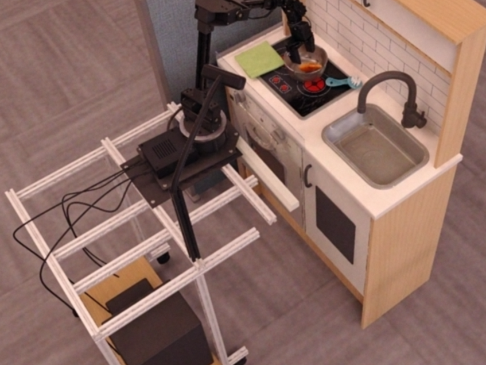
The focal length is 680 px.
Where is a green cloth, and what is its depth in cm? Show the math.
Position in the image: (250, 58)
Edge pixels: (242, 68), (276, 51)
Size in pixels = sqrt((276 - 242)^2 + (68 - 51)^2) = 38 px
Physical size: about 11.0 cm
Depth = focal length * physical size / size in pixels = 680 * 11.0 / 38 = 196.8 cm
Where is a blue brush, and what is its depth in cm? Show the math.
Position in the image: (350, 81)
Edge pixels: (325, 81), (362, 81)
Size in pixels = 362 - 325 = 37 px
Physical size: about 9.8 cm
Depth = focal length * physical size / size in pixels = 680 * 9.8 / 37 = 180.1 cm
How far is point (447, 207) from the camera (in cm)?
232.8
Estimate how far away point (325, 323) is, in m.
2.083
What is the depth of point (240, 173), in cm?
229.8
